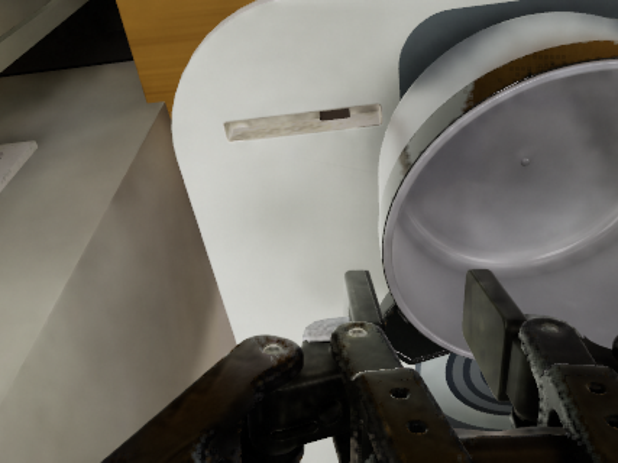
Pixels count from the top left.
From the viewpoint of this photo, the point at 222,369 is 11.2 centimeters away.
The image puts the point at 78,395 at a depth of 48.2 centimeters.
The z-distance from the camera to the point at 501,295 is 14.7 centimeters.
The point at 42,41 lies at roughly 107.8 centimeters from the camera.
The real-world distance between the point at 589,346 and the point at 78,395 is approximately 44.7 centimeters.
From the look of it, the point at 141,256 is 63.9 centimeters from the camera.
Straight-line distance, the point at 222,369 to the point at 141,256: 55.2 centimeters.
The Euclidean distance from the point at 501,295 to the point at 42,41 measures 113.4 centimeters.
